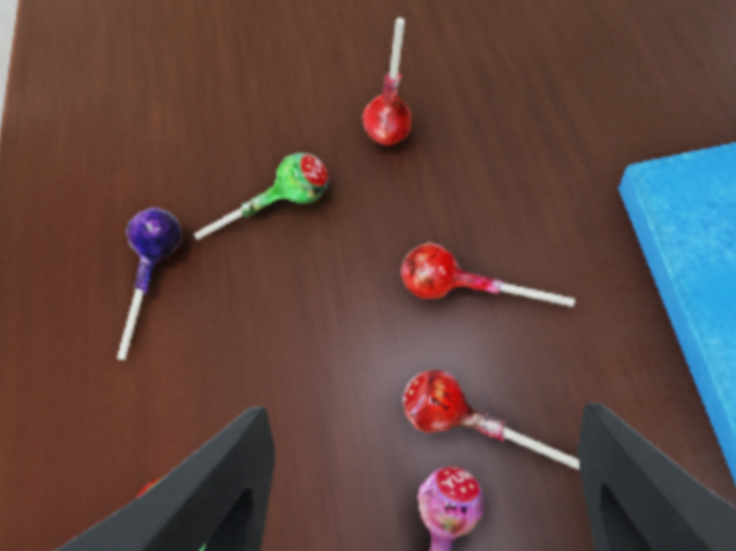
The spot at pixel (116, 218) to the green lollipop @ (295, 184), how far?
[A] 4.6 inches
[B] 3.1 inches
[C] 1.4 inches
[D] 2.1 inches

A

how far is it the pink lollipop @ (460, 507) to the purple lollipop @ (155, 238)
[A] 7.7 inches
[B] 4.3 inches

A

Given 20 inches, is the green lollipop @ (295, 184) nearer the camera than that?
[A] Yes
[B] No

A

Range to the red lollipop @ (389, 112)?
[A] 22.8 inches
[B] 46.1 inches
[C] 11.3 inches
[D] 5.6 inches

C

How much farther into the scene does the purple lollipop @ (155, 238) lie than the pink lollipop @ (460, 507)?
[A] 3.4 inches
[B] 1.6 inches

A

